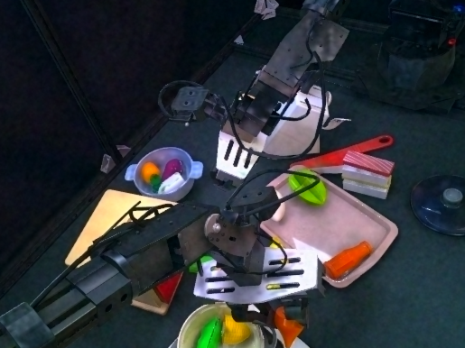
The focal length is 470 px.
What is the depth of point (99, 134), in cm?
92.0
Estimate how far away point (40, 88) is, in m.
0.809
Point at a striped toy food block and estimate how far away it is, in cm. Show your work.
Pixel: (383, 166)
Edges: (345, 156), (392, 170)
Span in pixels = √((392 - 345)² + (170 - 156)²) = 49 px
True span ≈ 7.7 cm
Distance from the camera = focal length · true span / span in pixels = 470 · 7.7 / 49 = 73.9 cm
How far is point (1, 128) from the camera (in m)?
0.776
